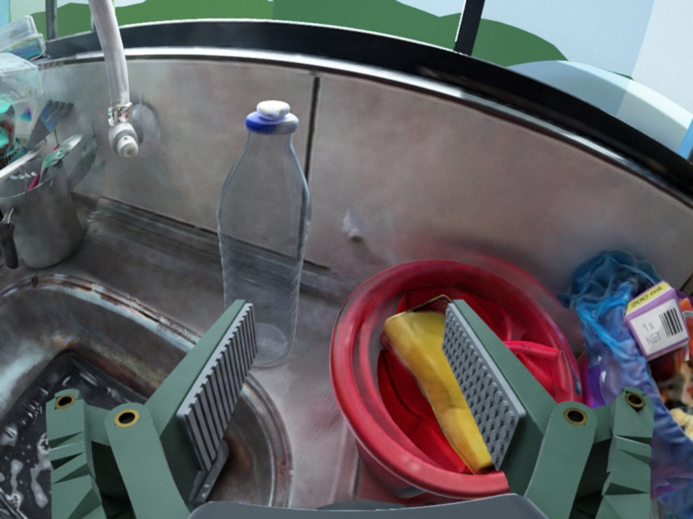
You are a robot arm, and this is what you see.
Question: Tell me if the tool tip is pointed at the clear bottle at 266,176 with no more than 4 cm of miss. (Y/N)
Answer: N

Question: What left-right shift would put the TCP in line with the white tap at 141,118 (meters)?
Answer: Left 0.212 m

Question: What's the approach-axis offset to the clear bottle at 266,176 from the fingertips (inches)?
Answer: Roughly 2.3 in

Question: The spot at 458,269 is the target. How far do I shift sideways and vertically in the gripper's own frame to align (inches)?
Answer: Right 3.5 in; down 0.7 in

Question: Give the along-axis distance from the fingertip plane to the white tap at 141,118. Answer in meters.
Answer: Roughly 0.188 m

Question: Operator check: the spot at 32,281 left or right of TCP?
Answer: Left

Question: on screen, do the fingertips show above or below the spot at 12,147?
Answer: Below

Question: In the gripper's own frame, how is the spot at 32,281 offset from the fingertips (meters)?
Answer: Left 0.400 m; down 0.049 m; forward 0.154 m

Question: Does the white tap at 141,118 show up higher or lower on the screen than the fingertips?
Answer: Higher

